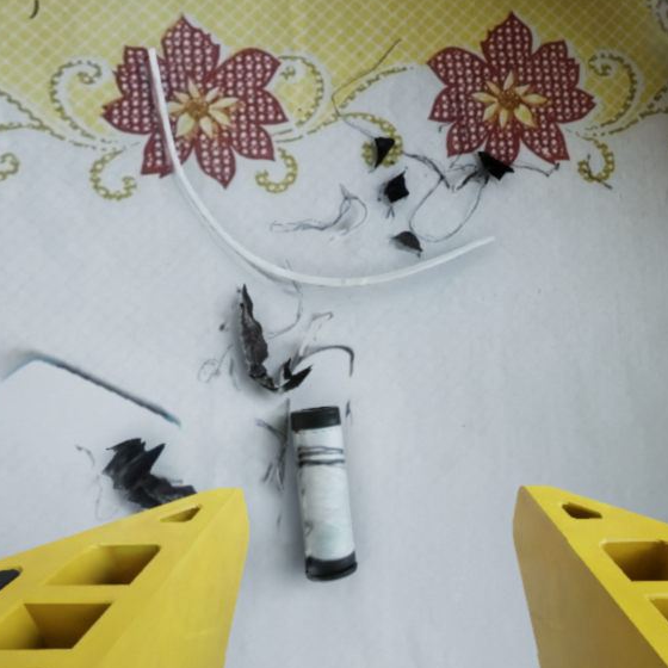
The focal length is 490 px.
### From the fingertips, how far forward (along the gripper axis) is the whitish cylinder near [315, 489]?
approx. 6.0 centimeters

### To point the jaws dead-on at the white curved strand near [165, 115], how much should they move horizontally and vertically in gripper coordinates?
8.2 centimeters to the left, 5.8 centimeters up

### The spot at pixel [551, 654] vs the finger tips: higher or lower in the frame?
lower

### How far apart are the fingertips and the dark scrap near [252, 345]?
approx. 11.0 centimeters

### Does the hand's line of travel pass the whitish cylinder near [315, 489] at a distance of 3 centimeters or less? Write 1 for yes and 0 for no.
0

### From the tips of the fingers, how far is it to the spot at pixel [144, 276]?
approx. 14.7 centimeters

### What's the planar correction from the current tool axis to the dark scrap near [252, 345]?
4.8 centimeters to the left, 1.8 centimeters down

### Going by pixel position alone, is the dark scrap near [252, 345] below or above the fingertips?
above

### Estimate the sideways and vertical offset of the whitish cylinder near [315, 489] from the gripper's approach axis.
2.3 centimeters to the left, 5.6 centimeters down

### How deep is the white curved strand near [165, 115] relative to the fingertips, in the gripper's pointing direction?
approx. 14.5 centimeters

